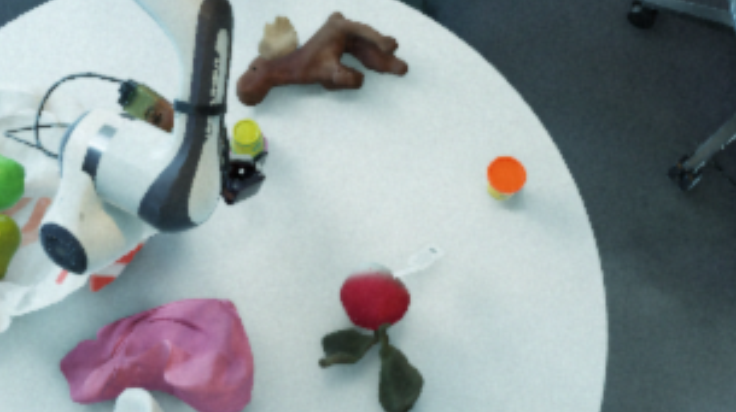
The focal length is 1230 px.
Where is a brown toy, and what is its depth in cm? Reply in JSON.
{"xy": [326, 68], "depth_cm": 166.4}
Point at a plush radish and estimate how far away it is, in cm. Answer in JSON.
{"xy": [368, 285], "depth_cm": 149.0}
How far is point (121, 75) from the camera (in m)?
1.713
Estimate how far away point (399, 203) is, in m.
1.640
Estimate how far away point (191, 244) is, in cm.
161.0
